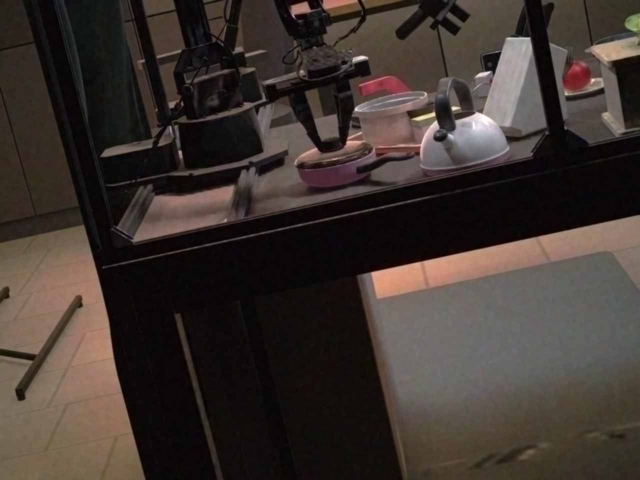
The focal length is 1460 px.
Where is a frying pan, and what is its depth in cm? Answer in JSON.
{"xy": [321, 176], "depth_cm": 202.5}
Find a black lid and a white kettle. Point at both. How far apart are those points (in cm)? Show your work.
Black lid: at (360, 150), depth ≈ 204.0 cm
White kettle: at (442, 153), depth ≈ 194.6 cm
Difference in the image plane ≈ 10.7 cm
Depth difference = 204.0 - 194.6 = 9.4 cm
Distance = √(difference in the image plane² + depth difference²) = √(10.7² + 9.4²) = 14.2 cm
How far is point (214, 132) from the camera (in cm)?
224.3
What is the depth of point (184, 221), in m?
2.059
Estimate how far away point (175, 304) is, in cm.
193.8
